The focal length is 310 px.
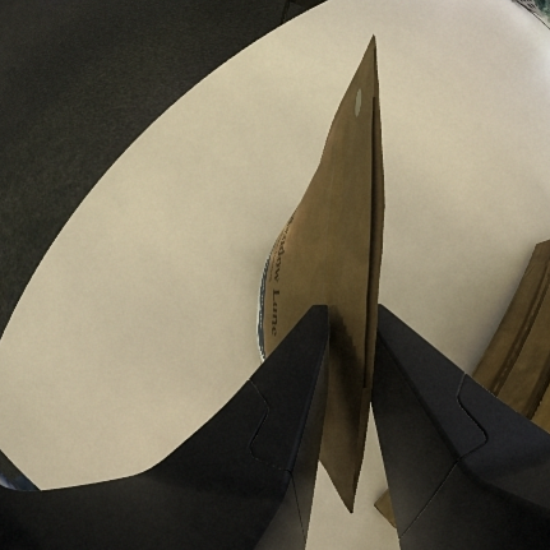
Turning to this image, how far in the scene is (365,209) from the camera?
0.203ft

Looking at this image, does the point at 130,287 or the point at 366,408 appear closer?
the point at 366,408

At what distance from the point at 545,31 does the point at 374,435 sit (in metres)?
1.179

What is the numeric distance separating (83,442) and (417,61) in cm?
56.2

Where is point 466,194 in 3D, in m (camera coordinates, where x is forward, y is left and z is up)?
(0.281, -0.204, 0.088)

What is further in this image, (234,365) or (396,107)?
(396,107)

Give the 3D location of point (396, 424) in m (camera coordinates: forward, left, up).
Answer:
(0.048, -0.021, -0.027)

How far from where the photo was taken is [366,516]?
21.1 cm

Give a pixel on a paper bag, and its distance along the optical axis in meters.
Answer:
(338, 277), 0.077 meters

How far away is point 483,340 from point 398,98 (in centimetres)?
28.2

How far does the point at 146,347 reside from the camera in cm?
22.4

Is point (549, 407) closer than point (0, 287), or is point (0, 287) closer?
point (549, 407)

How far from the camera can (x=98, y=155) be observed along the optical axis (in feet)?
3.305

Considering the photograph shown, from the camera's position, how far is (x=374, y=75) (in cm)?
6.4

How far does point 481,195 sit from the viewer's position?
284 mm

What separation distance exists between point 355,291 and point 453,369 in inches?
1.05

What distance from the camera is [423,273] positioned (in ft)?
0.846

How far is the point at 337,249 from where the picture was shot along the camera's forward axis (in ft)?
0.265
